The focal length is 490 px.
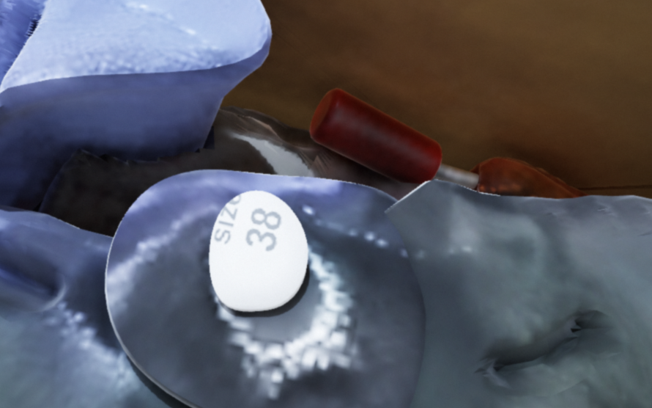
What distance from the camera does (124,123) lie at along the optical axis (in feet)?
0.673

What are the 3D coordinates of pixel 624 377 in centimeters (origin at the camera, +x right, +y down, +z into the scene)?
(9.5, 5.5, 15.5)

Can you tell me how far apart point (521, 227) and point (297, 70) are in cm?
18.6

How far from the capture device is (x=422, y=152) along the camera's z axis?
0.958 ft

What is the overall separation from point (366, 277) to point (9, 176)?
0.166 m

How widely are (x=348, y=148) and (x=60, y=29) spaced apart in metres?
0.161

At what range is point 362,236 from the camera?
0.605 ft

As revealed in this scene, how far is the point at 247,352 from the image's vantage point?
0.483 ft

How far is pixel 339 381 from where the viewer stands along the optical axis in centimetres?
15.2

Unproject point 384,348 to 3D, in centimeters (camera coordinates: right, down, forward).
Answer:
(1.9, 4.7, 16.0)

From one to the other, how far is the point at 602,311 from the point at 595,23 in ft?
0.463

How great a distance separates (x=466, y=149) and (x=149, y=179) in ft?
0.730

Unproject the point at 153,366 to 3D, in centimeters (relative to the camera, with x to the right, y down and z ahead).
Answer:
(-5.1, 4.8, 14.5)

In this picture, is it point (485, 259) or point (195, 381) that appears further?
point (485, 259)

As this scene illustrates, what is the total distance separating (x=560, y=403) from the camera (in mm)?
148

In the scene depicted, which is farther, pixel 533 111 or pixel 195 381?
pixel 533 111

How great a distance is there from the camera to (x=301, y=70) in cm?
31.8

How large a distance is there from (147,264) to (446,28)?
0.192 m

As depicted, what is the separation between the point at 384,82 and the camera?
12.13 inches

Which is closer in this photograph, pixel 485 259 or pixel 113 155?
pixel 485 259

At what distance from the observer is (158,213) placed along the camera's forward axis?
166 millimetres

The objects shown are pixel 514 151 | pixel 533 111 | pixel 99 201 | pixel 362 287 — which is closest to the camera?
pixel 362 287

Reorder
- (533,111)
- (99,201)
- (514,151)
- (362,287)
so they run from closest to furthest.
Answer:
(362,287) → (99,201) → (533,111) → (514,151)
